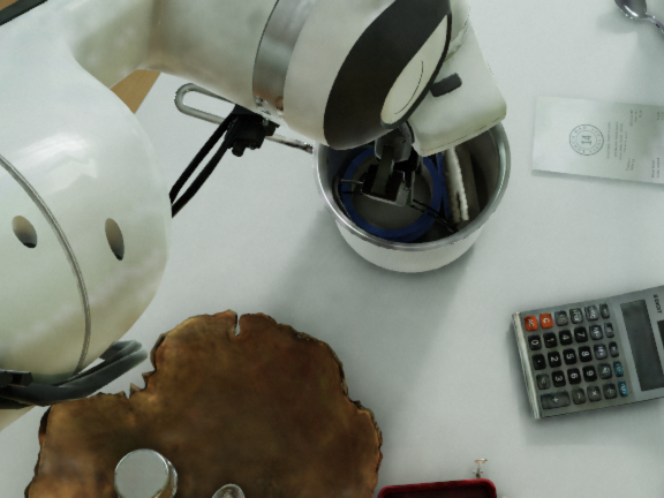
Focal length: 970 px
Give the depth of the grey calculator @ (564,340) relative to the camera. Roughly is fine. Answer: 34 inches
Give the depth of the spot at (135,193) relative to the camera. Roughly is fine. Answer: 13 inches
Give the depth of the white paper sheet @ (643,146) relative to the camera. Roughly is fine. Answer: 37 inches
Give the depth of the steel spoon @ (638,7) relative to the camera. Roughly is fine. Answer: 39 inches
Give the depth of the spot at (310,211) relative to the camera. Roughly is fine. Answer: 37 inches
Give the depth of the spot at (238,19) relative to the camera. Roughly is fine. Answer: 20 inches
